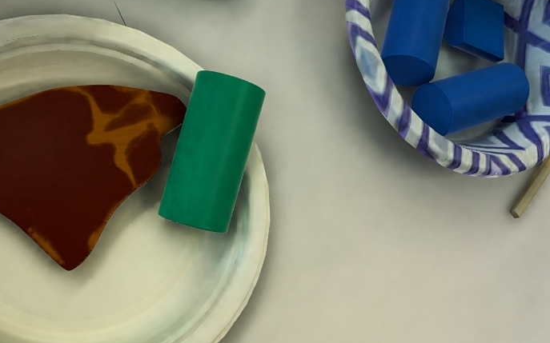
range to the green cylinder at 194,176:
8.2 in
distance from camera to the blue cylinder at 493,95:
11.1 in
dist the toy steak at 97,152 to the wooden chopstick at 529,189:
9.6 in
